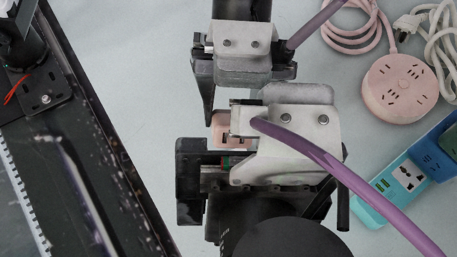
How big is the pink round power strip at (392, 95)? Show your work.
Actual span: about 10.6 cm
Edge pixels: (373, 115), (425, 63)
Span in pixels = sqrt((425 - 373)^2 + (115 - 63)^2) = 74 px
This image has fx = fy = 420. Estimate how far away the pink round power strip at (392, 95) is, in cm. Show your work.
Distance = focal length * actual span / span in pixels = 420 * 10.6 / 74 = 60.2 cm
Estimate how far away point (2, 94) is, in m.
0.600
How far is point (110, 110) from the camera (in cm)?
60.3
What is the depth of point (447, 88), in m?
0.606
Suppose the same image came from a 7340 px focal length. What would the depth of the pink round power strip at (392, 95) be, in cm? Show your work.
Distance = focal length * actual span / span in pixels = 7340 * 10.6 / 74 = 1051.4 cm
